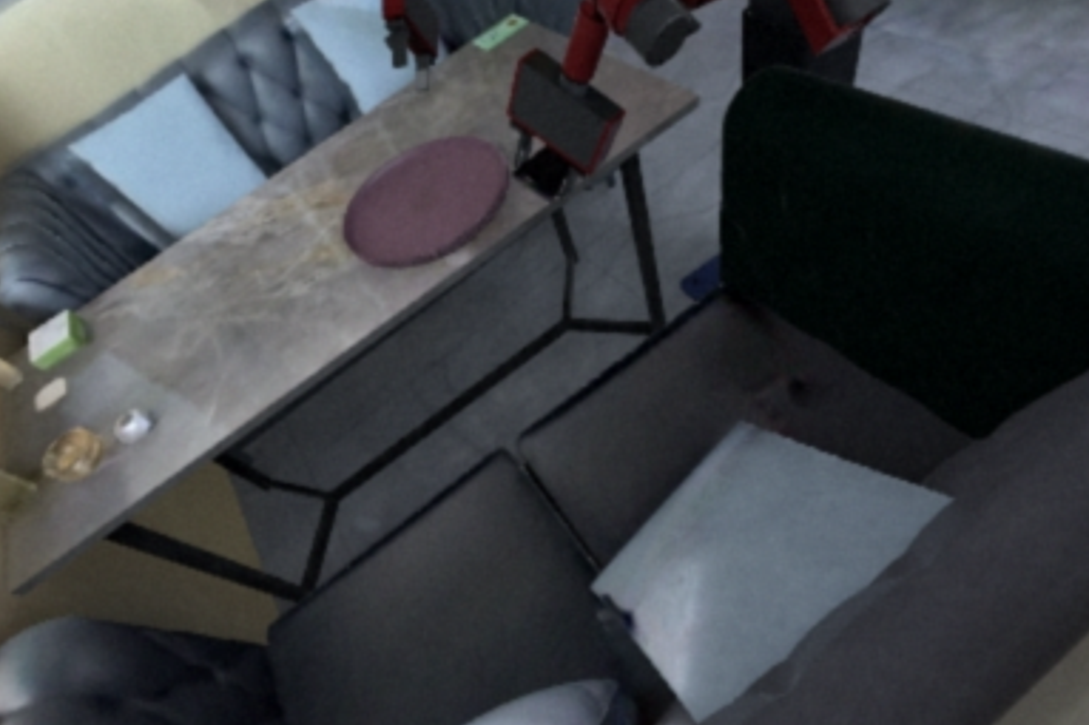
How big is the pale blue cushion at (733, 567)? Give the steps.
Actual size ~ 37.4 cm
Opposite edges: (642, 650), (850, 462)
Size in pixels = sqrt((850 - 642)**2 + (650 - 462)**2) = 280 px
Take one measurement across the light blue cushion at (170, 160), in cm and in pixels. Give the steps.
Actual size ~ 37.2 cm
Opposite edges: (126, 196), (220, 122)
Size in pixels = sqrt((220 - 126)**2 + (196 - 122)**2) = 120 px
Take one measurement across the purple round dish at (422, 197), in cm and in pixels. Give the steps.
Actual size ~ 35.5 cm
Opposite edges: (344, 239), (506, 159)
Size in pixels = sqrt((506 - 344)**2 + (239 - 159)**2) = 181 px
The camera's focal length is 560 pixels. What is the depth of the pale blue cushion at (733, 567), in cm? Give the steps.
Distance from the camera = focal length * actual size / size in pixels = 560 * 37.4 / 280 = 74.8 cm
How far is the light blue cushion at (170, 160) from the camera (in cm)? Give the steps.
Distance from the camera = focal length * actual size / size in pixels = 560 * 37.2 / 120 = 173.6 cm
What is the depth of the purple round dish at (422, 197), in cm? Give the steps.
Distance from the camera = focal length * actual size / size in pixels = 560 * 35.5 / 181 = 109.8 cm
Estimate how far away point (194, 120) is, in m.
1.738
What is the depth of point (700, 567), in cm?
74.0
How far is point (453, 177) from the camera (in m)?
1.115
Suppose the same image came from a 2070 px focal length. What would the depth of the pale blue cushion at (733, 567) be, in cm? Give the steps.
Distance from the camera = focal length * actual size / size in pixels = 2070 * 37.4 / 280 = 276.5 cm
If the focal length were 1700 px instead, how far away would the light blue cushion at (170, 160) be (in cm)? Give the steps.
Distance from the camera = focal length * actual size / size in pixels = 1700 * 37.2 / 120 = 527.0 cm
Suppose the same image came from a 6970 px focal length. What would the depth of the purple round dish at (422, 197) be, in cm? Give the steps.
Distance from the camera = focal length * actual size / size in pixels = 6970 * 35.5 / 181 = 1367.0 cm
